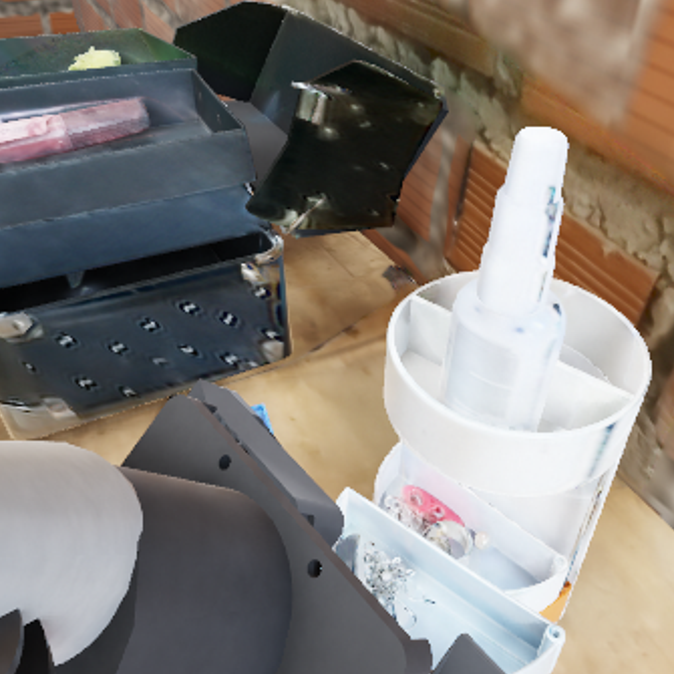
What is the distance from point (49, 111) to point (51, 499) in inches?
15.53

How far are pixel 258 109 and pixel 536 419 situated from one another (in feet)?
1.476

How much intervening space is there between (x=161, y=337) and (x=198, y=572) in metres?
0.291

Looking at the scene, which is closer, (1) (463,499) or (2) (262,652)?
(2) (262,652)

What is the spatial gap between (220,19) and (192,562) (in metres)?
0.529

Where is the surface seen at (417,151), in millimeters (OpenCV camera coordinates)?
(52, -119, 430)

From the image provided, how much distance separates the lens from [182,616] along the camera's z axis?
0.130m

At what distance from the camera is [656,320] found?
1.135 feet

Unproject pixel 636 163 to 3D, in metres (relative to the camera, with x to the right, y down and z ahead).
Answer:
(0.151, -0.087, 0.328)

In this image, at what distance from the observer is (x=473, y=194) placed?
1.504ft

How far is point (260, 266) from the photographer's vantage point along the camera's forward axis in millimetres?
415

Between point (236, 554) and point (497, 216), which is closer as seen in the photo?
point (236, 554)

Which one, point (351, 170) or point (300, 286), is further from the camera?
point (300, 286)

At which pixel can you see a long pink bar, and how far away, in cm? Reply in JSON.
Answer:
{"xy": [73, 129], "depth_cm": 42.0}

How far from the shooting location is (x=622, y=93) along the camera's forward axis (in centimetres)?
32.3

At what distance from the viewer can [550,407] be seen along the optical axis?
0.262m

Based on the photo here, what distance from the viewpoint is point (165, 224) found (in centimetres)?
39.9

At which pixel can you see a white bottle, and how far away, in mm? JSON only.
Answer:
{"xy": [514, 337], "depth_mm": 210}

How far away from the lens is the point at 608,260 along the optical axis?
36.4 centimetres

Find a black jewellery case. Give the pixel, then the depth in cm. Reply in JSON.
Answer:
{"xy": [75, 284], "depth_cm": 54.1}
